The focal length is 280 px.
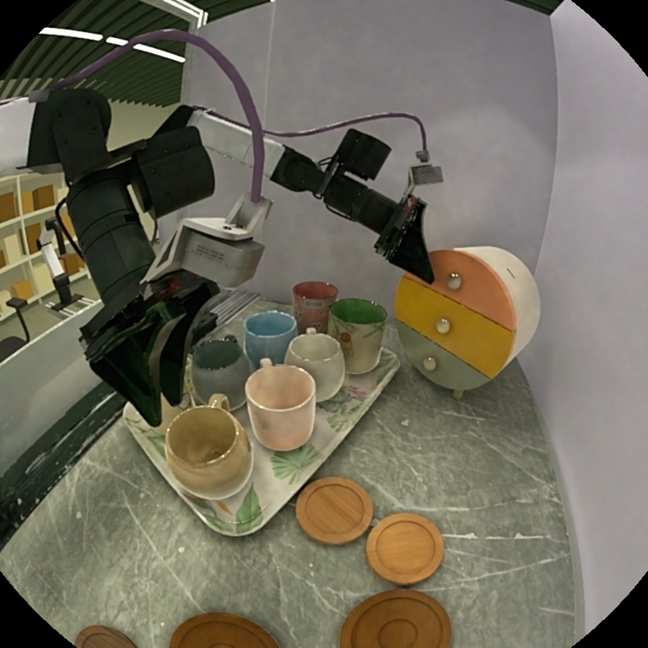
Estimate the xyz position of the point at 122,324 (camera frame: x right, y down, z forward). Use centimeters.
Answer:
(-14.0, 0.0, 16.1)

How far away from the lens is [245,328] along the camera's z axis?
18.01 inches

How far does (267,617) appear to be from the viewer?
0.16 meters

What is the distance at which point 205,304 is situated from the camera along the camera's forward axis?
212 mm

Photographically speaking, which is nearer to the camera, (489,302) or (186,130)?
(186,130)

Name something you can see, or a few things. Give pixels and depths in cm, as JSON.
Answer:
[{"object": "light brown coaster", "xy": [406, 542], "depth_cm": 23.8}, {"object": "floral cup", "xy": [348, 319], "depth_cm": 55.4}, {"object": "round drawer box", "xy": [450, 317], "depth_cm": 41.9}, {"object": "pink cup", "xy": [292, 389], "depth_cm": 39.3}, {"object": "tan cup", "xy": [197, 432], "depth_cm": 31.9}]

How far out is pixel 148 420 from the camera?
0.646 ft

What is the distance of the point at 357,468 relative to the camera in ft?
1.12

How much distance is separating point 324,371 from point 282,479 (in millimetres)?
161

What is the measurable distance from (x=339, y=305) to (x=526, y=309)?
335 mm

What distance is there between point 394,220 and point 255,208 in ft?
0.79

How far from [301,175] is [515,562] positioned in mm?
586

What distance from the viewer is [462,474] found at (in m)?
0.32

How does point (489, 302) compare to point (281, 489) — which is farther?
point (489, 302)

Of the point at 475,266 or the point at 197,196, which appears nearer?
the point at 197,196

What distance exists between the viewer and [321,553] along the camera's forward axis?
0.770 ft

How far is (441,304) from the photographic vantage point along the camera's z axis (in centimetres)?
42.8

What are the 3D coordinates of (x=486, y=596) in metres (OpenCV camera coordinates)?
(0.178, 0.299, 0.164)
